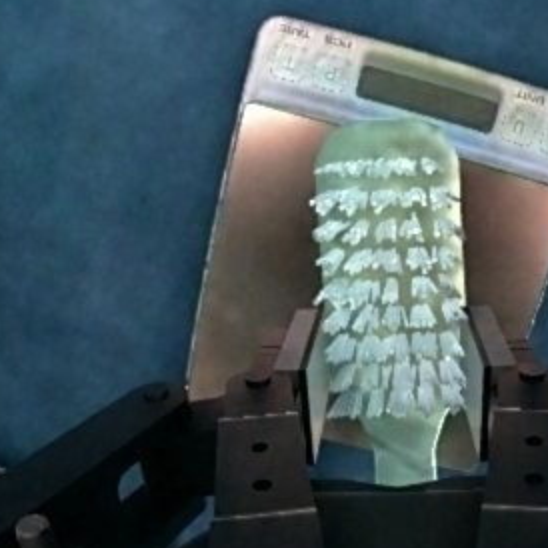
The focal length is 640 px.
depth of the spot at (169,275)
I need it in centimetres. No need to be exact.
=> 22
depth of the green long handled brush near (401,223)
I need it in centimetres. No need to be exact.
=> 15
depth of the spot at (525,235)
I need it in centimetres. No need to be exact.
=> 17
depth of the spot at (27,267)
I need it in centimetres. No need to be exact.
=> 23
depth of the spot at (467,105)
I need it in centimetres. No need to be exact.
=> 17
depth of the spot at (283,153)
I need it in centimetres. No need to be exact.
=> 18
